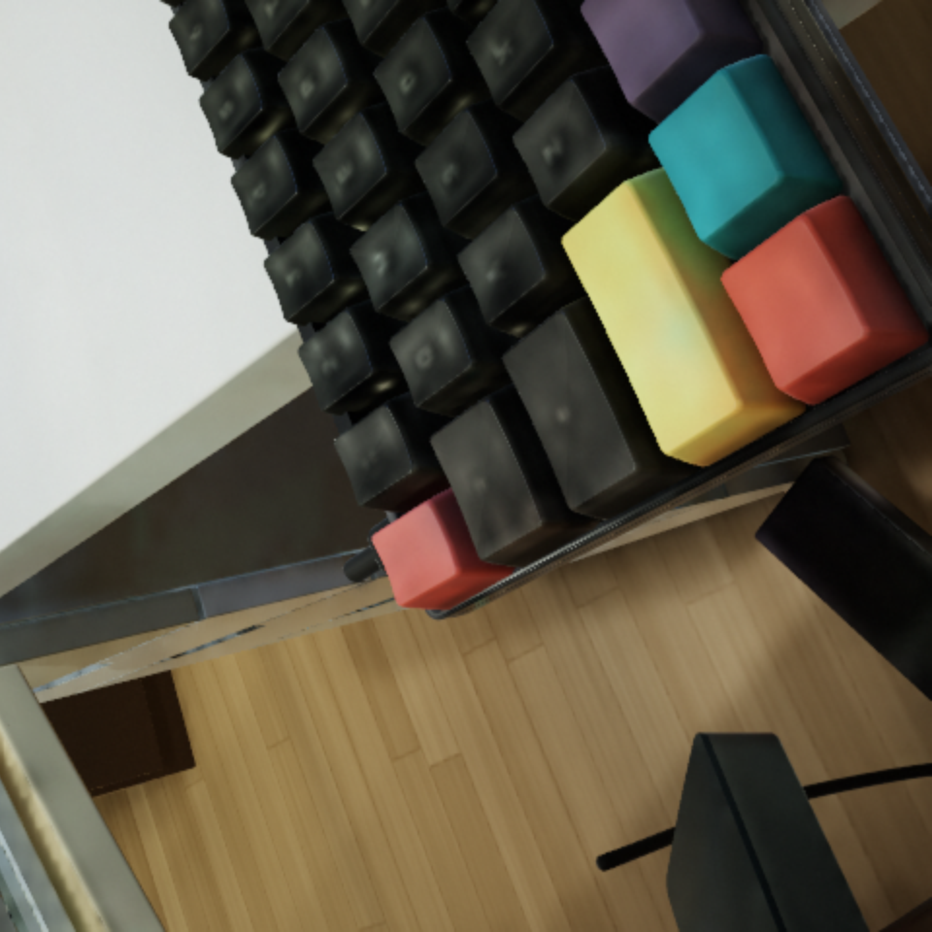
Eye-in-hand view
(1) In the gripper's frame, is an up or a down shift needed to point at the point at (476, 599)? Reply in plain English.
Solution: In the gripper's frame, pointing straight at the point at (476, 599) requires the gripper to move down.
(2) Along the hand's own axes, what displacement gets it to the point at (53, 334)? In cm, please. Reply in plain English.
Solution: Move the gripper 7.2 cm left, 7.6 cm down and 25.1 cm forward.
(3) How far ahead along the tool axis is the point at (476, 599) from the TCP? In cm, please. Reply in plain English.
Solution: It's 7.5 cm.
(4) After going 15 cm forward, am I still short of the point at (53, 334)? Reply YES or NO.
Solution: YES
